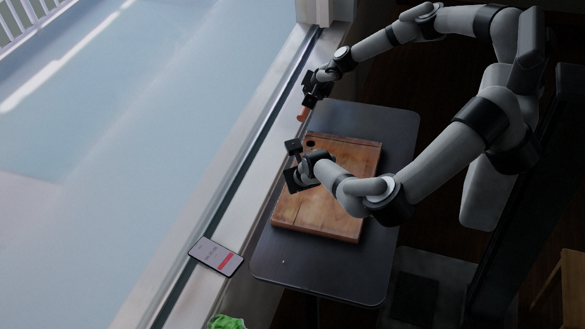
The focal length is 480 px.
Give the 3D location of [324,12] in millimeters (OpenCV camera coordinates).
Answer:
(141, -676, 2134)

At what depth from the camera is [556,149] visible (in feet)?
3.426

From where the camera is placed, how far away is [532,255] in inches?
51.49

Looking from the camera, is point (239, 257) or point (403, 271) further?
point (403, 271)

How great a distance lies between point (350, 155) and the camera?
156.9cm

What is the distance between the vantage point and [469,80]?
9.676ft

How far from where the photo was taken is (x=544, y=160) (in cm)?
107.4

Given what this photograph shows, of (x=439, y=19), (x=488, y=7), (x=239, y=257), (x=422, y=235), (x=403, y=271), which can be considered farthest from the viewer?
(x=422, y=235)

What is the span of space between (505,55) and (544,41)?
0.605 feet

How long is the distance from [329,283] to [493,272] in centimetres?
51.3

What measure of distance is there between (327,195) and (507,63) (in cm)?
61.6

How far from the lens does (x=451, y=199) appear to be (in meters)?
2.322

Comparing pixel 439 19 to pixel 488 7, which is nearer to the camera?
pixel 488 7

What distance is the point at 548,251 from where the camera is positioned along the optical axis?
2098 millimetres

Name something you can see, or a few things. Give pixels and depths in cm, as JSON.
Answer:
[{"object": "smartphone", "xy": [205, 252], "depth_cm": 135.6}]

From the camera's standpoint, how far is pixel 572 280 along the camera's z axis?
155.1 centimetres

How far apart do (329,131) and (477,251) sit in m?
0.949

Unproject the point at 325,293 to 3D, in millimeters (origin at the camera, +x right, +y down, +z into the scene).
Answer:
(86, 337, 1258)
